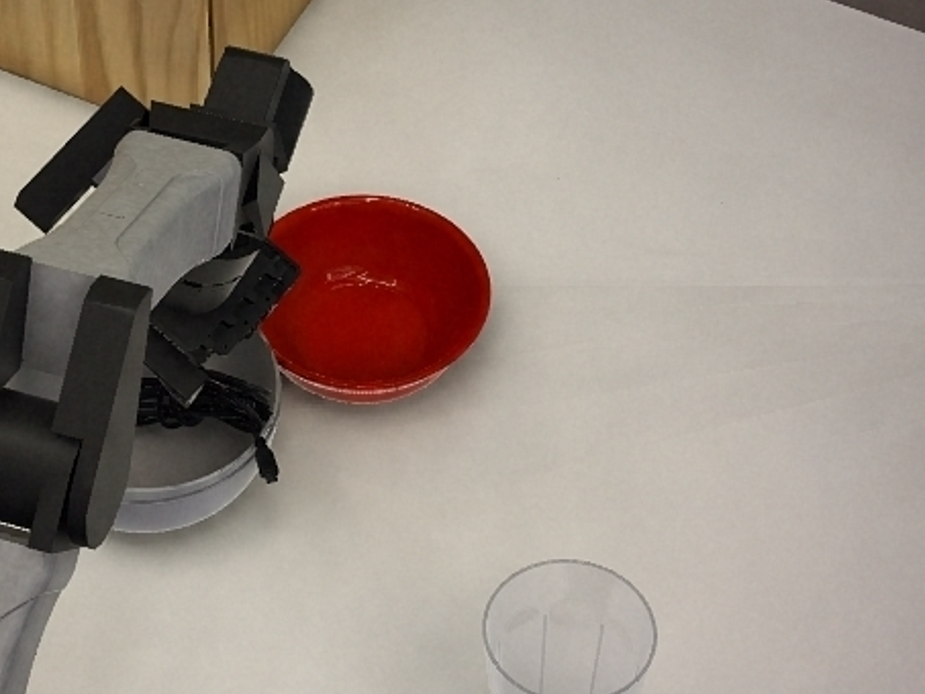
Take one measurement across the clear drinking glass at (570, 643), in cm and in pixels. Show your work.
True span ≈ 9.5 cm
Endpoints: (484, 643), (656, 643)
Apparent span = 656 - 484 = 172 px
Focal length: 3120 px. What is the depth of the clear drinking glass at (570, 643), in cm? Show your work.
Depth = focal length * true span / apparent span = 3120 * 9.5 / 172 = 172.3 cm
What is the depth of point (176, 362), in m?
1.813
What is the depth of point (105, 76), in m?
2.145
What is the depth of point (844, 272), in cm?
205.2
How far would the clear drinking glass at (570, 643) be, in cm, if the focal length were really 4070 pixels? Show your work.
Depth = focal length * true span / apparent span = 4070 * 9.5 / 172 = 224.8 cm
